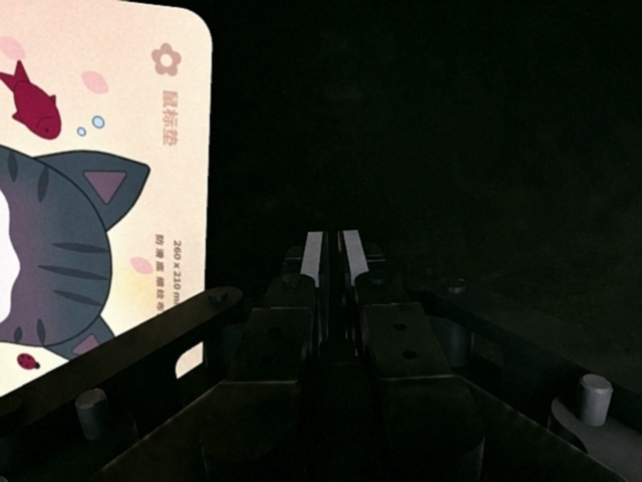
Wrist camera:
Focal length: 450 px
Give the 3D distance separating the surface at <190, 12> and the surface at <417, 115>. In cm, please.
About 12.0cm

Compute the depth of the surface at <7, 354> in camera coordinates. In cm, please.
About 28.6cm

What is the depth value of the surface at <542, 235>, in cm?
About 24.7cm

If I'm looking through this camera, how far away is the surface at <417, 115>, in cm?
About 22.7cm

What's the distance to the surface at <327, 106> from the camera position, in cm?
About 22.7cm

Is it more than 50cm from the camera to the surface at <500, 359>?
Nope

